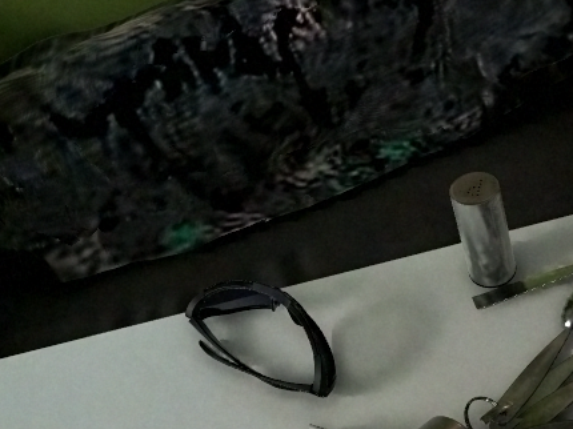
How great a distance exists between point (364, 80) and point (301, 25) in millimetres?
94

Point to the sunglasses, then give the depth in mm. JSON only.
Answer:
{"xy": [212, 301], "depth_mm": 743}

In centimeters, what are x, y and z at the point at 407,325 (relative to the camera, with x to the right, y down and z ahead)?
(8.3, 7.7, 69.6)

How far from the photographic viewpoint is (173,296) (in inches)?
43.21

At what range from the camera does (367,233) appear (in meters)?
1.083

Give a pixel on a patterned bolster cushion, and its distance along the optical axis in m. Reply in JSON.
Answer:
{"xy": [468, 44], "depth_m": 1.060}

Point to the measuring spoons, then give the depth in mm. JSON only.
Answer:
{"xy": [532, 396], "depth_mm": 625}

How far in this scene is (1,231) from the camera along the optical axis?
1.143 meters

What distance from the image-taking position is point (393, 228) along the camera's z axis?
1077mm

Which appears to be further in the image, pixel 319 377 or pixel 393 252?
pixel 393 252

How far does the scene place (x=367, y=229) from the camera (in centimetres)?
108.7

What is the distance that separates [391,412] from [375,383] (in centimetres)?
2.7

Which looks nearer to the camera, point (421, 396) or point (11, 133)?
point (421, 396)

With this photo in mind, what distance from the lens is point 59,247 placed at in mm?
1131

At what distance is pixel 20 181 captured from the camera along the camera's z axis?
1.122 metres

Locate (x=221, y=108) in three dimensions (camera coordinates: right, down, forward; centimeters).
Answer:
(-7.2, -11.7, 109.7)

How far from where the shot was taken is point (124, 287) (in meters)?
1.132

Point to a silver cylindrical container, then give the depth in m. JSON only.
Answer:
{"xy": [475, 216], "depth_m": 0.653}

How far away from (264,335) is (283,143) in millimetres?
442

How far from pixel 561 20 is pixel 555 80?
0.134 meters

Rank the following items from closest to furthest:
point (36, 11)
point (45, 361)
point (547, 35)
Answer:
1. point (45, 361)
2. point (547, 35)
3. point (36, 11)
